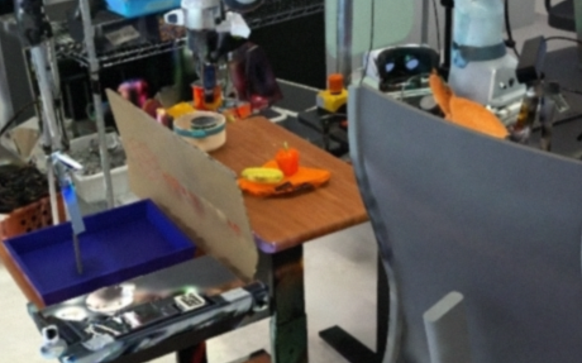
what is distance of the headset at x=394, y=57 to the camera 238 cm
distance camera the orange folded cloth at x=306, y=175 196 cm
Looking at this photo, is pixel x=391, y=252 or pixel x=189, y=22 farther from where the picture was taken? pixel x=189, y=22
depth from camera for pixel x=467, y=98 220 cm
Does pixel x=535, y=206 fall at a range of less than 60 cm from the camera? no
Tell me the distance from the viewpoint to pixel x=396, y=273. 160 cm
